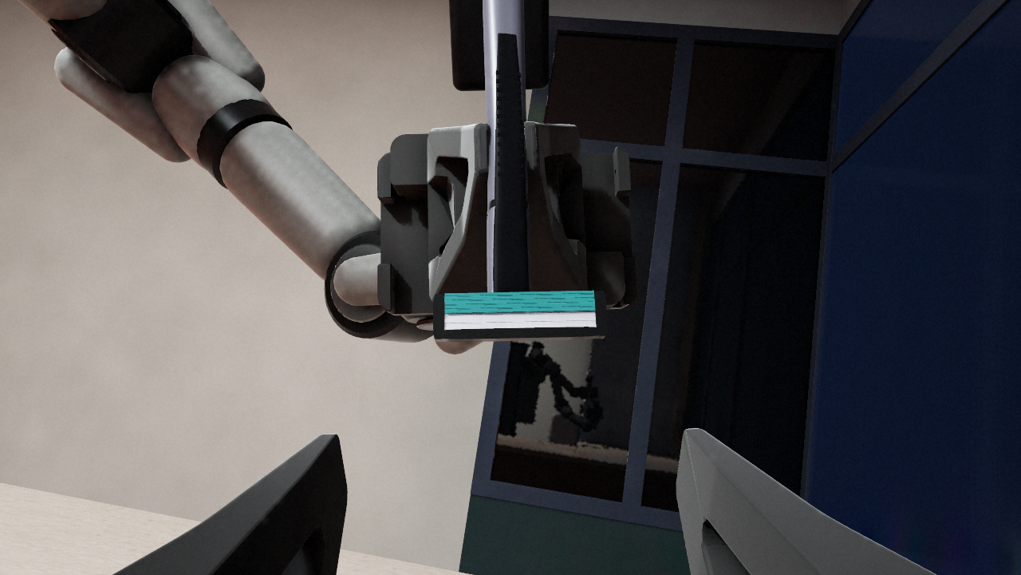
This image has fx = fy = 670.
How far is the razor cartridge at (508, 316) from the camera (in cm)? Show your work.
True size: about 4.0 cm
Opposite edges: (433, 318), (606, 314)
Size in the image = sqrt((606 - 433)^2 + (318 - 314)^2) = 173 px
Distance = focal length * true size / size in the image = 670 * 4.0 / 173 = 15.5 cm
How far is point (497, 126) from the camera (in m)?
0.178
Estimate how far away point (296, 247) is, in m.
0.422
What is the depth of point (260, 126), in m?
0.445
